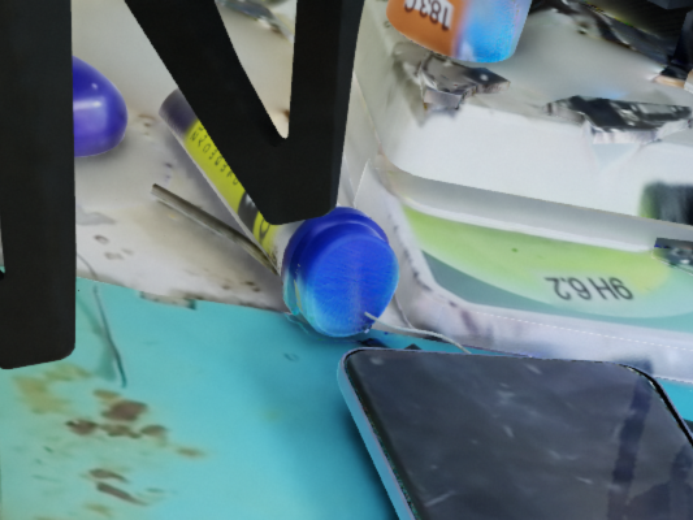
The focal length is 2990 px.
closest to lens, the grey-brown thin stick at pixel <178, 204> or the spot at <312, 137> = spot at <312, 137>
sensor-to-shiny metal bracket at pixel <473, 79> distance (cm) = 72
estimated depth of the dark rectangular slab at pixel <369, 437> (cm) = 62
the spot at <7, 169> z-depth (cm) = 47
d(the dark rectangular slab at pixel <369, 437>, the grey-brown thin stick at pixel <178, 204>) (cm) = 11
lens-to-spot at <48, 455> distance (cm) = 60
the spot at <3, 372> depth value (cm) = 63
